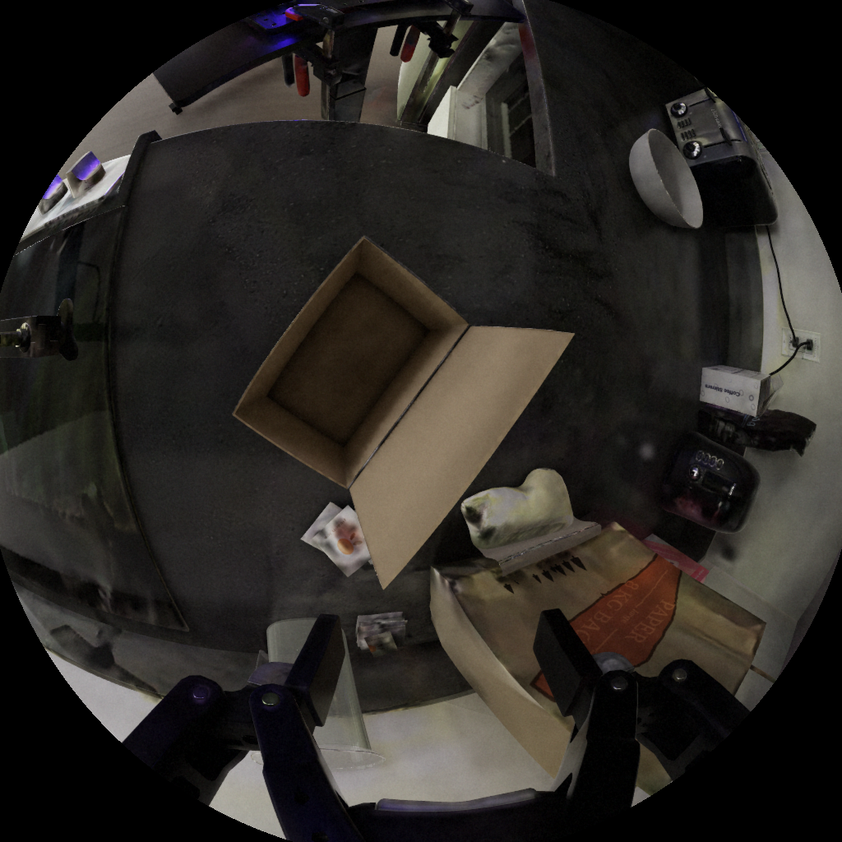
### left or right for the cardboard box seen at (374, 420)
left

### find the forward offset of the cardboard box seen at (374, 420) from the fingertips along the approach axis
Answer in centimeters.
~13.1 cm

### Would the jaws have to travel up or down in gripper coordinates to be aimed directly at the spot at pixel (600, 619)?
down

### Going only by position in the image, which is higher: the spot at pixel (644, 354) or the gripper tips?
the spot at pixel (644, 354)

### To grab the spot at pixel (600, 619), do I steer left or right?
right

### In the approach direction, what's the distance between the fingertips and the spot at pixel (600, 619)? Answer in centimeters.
~9.6 cm

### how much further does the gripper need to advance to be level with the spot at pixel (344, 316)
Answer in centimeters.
~14.2 cm

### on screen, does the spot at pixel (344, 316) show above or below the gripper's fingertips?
above

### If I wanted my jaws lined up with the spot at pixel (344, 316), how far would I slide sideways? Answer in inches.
left: 2.7 in

